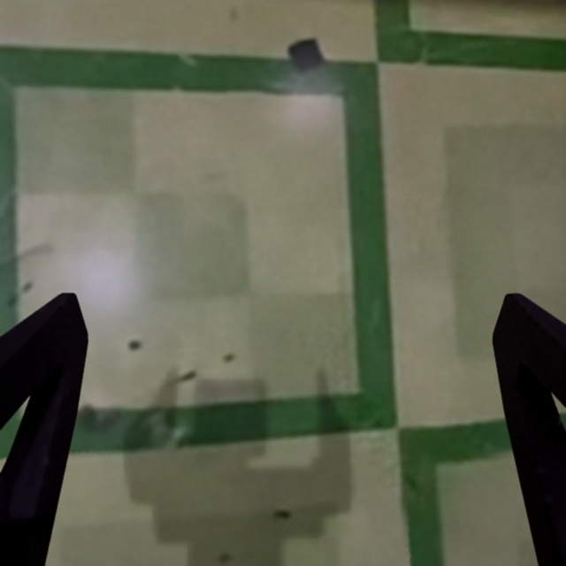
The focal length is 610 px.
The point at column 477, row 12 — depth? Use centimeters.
50.7 centimeters.
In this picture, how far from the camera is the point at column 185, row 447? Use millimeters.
432 millimeters.
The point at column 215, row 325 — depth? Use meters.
0.443 meters.
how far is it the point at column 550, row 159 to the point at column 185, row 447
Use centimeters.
37.2 centimeters.
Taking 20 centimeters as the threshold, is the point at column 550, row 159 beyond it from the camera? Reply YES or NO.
YES.
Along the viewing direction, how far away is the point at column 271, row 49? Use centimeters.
46.8 centimeters.
